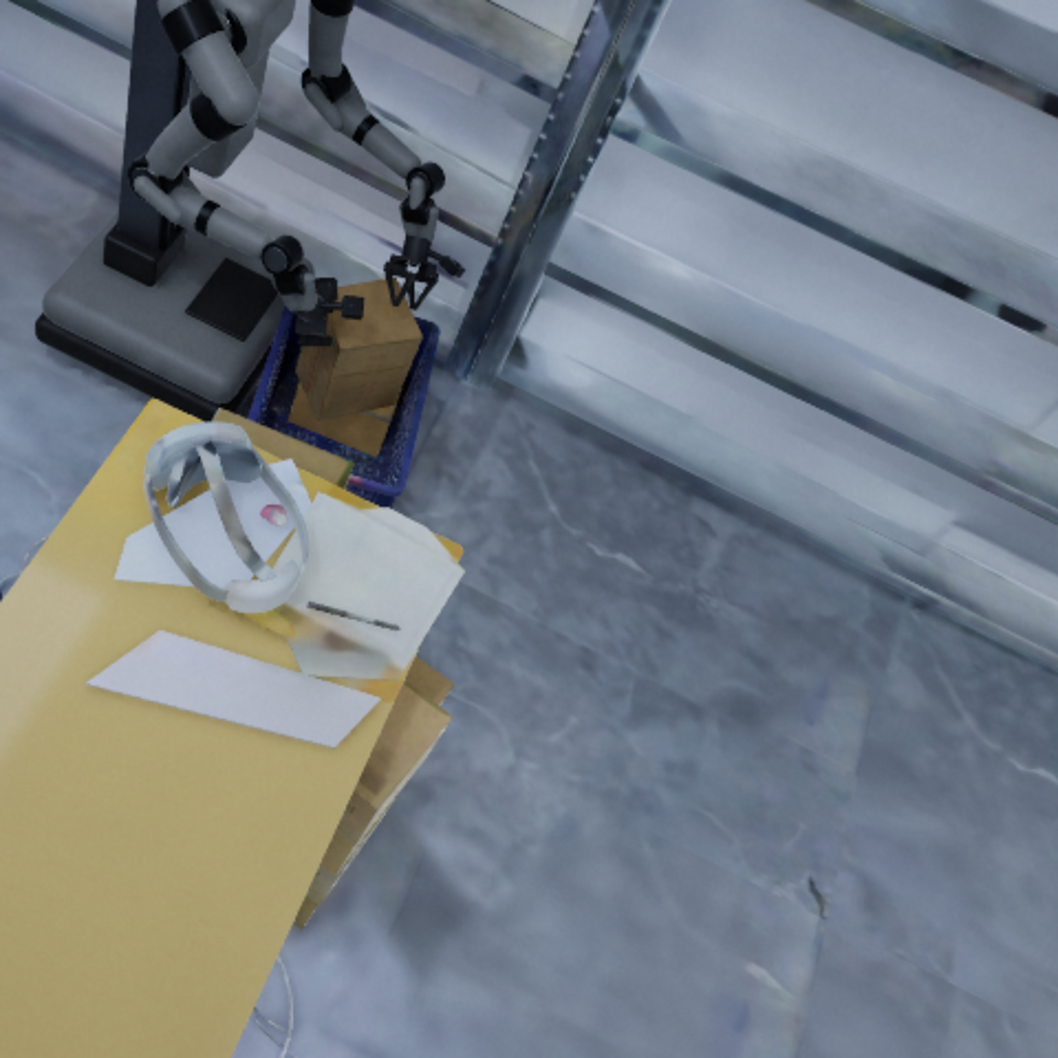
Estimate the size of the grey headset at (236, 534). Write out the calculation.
True size ≈ 31.1 cm
Endpoints: (168, 432), (283, 603)
Size in pixels = √((283 − 168)² + (603 − 432)²) = 206 px
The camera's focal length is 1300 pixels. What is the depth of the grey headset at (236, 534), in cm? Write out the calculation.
Depth = focal length × true size / size in pixels = 1300 × 31.1 / 206 = 196.3 cm
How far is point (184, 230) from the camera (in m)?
2.896
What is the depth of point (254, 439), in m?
2.122
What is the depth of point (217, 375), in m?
2.793
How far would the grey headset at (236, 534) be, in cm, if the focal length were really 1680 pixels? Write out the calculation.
Depth = focal length × true size / size in pixels = 1680 × 31.1 / 206 = 253.6 cm
